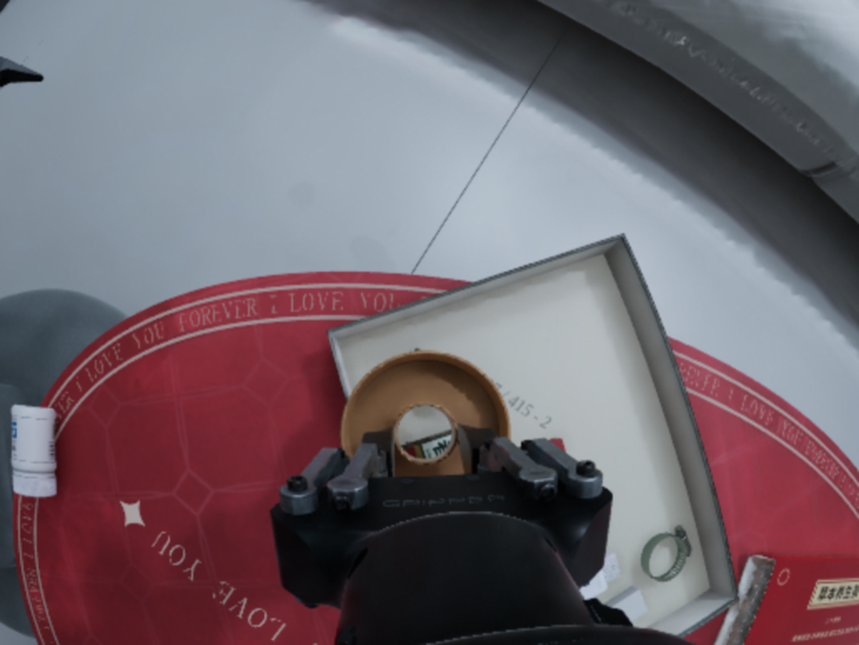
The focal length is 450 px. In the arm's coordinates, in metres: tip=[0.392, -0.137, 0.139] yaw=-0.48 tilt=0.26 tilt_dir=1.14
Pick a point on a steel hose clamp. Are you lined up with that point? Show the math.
Steel hose clamp: pixel (681, 532)
Going straight down, the gripper lands at: (421, 426)
Offset right in the picture ≈ 0.185 m
Offset up in the picture ≈ -0.099 m
Picture right, in the arm's axes = (cos(yaw), sin(yaw)) = (cos(-0.48), sin(-0.48)) = (0.887, -0.462)
Picture up, in the arm's axes = (-sin(yaw), cos(yaw)) = (0.462, 0.887)
Move = offset right × picture right + offset up × picture up = 0.185 × (0.887, -0.462) + (-0.099) × (0.462, 0.887) = (0.118, -0.173) m
Goal = tip + move = (0.392, -0.137) + (0.118, -0.173) = (0.510, -0.310) m
Length of the move = √(0.118² + (-0.173)²) = 0.209 m
Lined up (within 0.02 m)? 0.209 ≥ 0.02, so no
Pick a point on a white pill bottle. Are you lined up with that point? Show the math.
White pill bottle: pixel (39, 429)
Going straight down, the gripper lands at: (421, 426)
Offset right in the picture ≈ -0.294 m
Offset up in the picture ≈ -0.019 m
Picture right, in the arm's axes = (cos(yaw), sin(yaw)) = (cos(-0.48), sin(-0.48)) = (0.887, -0.462)
Picture up, in the arm's axes = (-sin(yaw), cos(yaw)) = (0.462, 0.887)
Move = offset right × picture right + offset up × picture up = -0.294 × (0.887, -0.462) + (-0.019) × (0.462, 0.887) = (-0.270, 0.119) m
Goal = tip + move = (0.392, -0.137) + (-0.270, 0.119) = (0.122, -0.018) m
Length of the move = √((-0.270)² + 0.119²) = 0.295 m
Lined up (within 0.02 m)? 0.295 ≥ 0.02, so no
